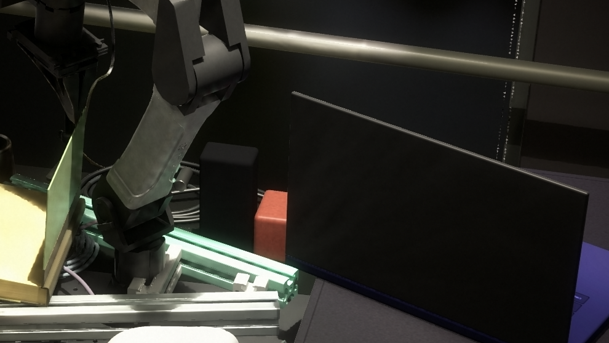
What's the camera depth reading for the cable near (80, 238)? No need to be exact.
Approx. 7 feet
I want to know how far pixel (6, 141) is from the camera. No need to be exact.
Approx. 7 feet
Pixel (146, 233) and pixel (544, 103): which of them is farther from the lens?
Pixel (544, 103)
Who's farther from the camera here, pixel (539, 268) or the light green hardcover book near (18, 215)?
The light green hardcover book near (18, 215)
Out of pixel (89, 254) and pixel (531, 249), which is closer in?
Pixel (531, 249)
I want to know how far the laptop near (371, 237) is from the camera. No need to be exact.
Approx. 6 feet
Where along the depth axis is pixel (481, 310), counting from the camera? No need to be exact.
Approx. 6 feet
